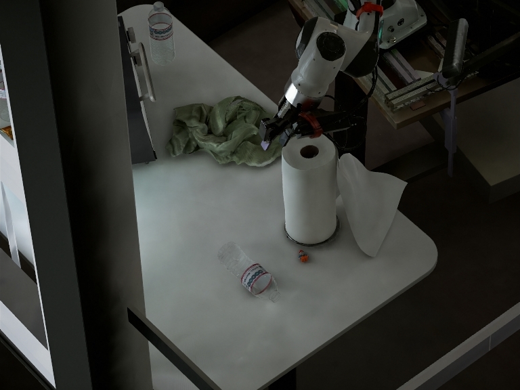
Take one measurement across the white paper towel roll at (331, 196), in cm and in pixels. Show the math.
Physical span ≈ 24.2 cm
Endpoints: (308, 243), (352, 155)
Span in the image = √((352 − 308)² + (243 − 155)²) = 98 px
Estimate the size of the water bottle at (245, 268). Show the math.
Physical span ≈ 19.1 cm
Endpoints: (222, 247), (278, 299)
Span in the image = √((278 − 222)² + (299 − 247)²) = 76 px
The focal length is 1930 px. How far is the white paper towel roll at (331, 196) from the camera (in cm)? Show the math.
Distance = focal length × physical span ÷ span in the image = 1930 × 24.2 ÷ 98 = 476.6 cm
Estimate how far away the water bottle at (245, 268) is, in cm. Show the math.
Distance = focal length × physical span ÷ span in the image = 1930 × 19.1 ÷ 76 = 485.0 cm
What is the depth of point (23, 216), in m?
4.785
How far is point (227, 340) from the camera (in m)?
4.529
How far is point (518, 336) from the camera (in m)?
5.448
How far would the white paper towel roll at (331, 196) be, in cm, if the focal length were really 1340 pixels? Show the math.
Distance = focal length × physical span ÷ span in the image = 1340 × 24.2 ÷ 98 = 330.9 cm
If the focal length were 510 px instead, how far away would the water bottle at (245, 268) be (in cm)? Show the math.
Distance = focal length × physical span ÷ span in the image = 510 × 19.1 ÷ 76 = 128.2 cm
